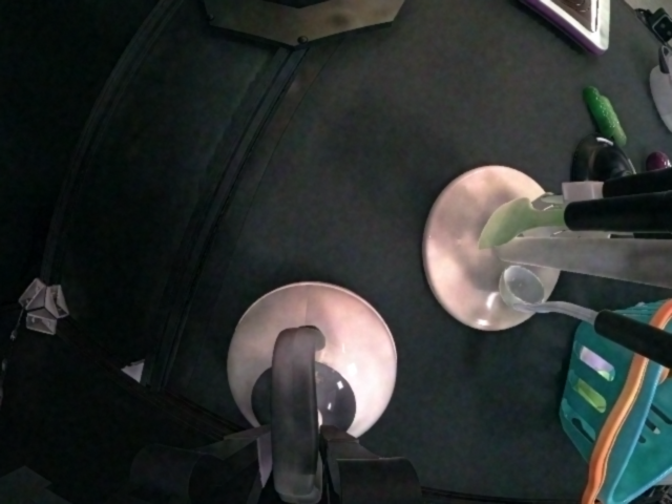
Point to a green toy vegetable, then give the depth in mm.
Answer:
(601, 109), 212 mm

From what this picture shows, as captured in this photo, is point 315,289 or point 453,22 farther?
point 453,22

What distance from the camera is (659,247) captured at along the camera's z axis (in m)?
0.074

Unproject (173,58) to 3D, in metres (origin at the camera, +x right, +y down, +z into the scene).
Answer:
(-0.159, -0.190, 0.233)

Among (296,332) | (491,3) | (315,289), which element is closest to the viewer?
(296,332)

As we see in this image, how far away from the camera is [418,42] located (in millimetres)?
228

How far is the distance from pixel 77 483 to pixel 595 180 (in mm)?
488

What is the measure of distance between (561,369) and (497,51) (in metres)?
0.321

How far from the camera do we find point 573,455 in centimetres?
24.6

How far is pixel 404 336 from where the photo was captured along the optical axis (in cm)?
24.1

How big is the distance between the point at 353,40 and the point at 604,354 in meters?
0.342

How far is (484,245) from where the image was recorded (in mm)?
192

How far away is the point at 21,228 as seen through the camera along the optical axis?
0.196 m

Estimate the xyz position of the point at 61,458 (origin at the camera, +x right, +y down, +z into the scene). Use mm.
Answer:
(-196, 147, 122)

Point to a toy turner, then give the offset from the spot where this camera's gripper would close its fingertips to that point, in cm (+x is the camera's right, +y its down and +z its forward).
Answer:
(616,213), offset (11.7, -9.9, -4.2)

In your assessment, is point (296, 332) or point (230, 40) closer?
point (296, 332)

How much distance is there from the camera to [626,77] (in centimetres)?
22.3

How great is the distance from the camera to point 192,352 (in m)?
0.245

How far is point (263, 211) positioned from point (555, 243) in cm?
20.8

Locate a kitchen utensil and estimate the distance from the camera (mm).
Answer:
[519,282], 211 mm
